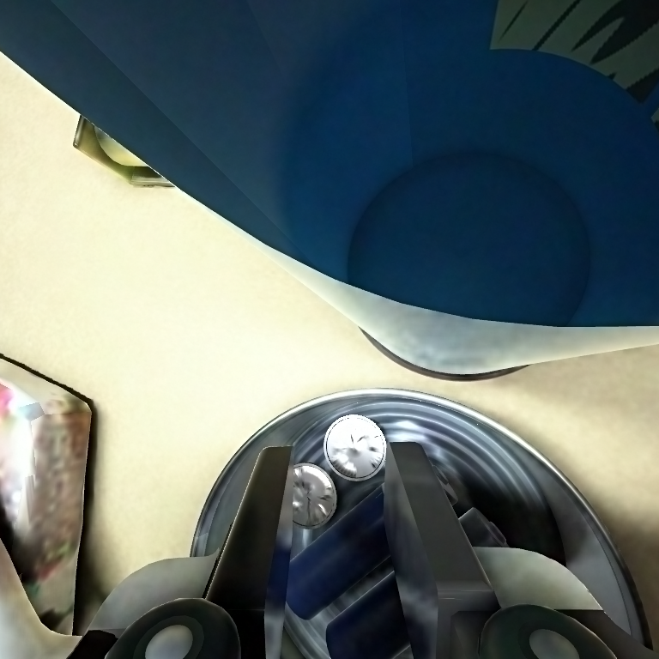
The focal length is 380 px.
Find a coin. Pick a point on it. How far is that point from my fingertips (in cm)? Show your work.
Where the fingertips would meet: pixel (340, 486), depth ~ 8.0 cm
Coin: pixel (349, 444), depth ~ 10.7 cm
Ahead = object depth - fingertip depth = 10.7 - 8.0 = 2.7 cm
Right of the fingertips ~ 0.4 cm
Down from the fingertips ~ -0.1 cm
Total distance = sqrt(ahead**2 + right**2 + down**2) = sqrt(2.7**2 + 0.4**2 + (-0.1)**2) = 2.7 cm
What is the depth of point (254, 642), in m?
0.04
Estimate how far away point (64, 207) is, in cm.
15.7
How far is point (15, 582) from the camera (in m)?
0.10
